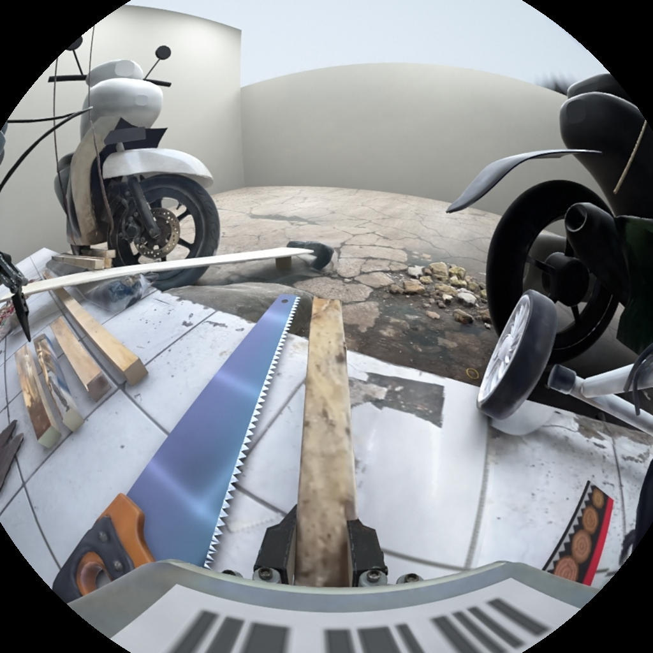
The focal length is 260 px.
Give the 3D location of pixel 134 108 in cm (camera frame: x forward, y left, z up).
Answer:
(49.8, 65.9, 74.7)

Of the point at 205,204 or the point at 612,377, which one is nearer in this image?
the point at 612,377

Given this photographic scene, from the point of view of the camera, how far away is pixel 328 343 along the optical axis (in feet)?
0.70

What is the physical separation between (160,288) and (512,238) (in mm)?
1005

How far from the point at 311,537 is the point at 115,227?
1.03 metres

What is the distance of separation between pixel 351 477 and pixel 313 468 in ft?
0.07

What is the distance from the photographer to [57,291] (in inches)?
17.20

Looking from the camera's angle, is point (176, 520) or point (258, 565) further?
point (176, 520)

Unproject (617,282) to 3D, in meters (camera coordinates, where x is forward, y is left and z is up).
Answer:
(0.239, -0.491, 0.074)

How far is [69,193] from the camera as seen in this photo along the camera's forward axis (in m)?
0.55

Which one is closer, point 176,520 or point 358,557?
point 358,557

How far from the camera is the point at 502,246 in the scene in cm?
39.4

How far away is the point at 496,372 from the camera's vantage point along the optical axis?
0.21 metres

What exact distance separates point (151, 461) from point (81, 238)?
1.08 metres

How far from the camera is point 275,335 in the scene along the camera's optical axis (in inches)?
12.94

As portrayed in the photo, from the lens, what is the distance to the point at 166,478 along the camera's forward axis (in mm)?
165

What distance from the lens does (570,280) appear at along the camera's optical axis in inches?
14.56
